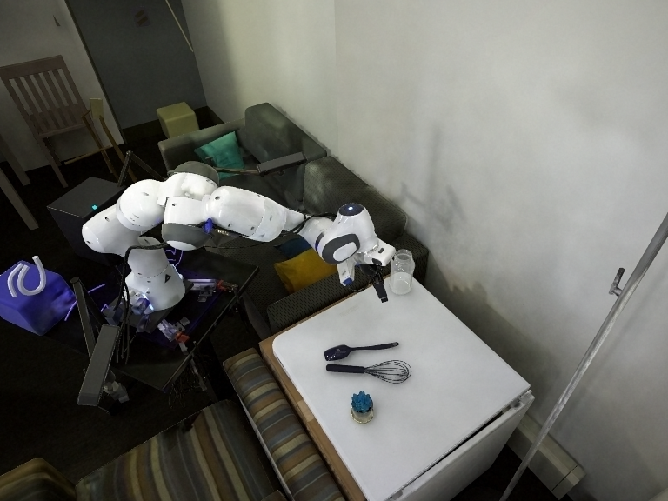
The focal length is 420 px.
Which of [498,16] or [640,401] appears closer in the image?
[498,16]

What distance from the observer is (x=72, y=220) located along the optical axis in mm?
1503

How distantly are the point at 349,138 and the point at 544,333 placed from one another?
3.963 feet

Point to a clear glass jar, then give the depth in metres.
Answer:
[397,282], 1.514 metres

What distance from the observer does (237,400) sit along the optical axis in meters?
2.007

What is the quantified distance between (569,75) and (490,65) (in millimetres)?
241

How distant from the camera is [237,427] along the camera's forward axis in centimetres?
148.3

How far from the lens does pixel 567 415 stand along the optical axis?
4.890 ft

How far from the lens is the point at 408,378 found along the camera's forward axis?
4.307 feet

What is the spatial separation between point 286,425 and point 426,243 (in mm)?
957

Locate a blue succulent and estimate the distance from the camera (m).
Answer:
(361, 404), 1.181 m

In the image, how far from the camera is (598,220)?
1.100 m

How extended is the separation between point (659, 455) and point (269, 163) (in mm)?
1483

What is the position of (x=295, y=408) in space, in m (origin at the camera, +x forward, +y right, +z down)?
(1.338, -0.124, 0.504)

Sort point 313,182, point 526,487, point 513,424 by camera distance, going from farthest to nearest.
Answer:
point 313,182 > point 526,487 > point 513,424

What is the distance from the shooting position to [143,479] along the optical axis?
1.358 meters

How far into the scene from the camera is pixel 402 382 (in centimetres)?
128.8

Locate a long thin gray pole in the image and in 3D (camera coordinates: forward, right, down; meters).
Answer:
[605, 328], at (0.803, 0.521, 0.149)

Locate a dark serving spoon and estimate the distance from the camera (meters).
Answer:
(344, 351), 1.362 meters

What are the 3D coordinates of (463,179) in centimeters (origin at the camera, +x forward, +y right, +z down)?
(147.2, 45.4, -24.9)

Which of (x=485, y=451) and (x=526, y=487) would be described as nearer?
(x=485, y=451)
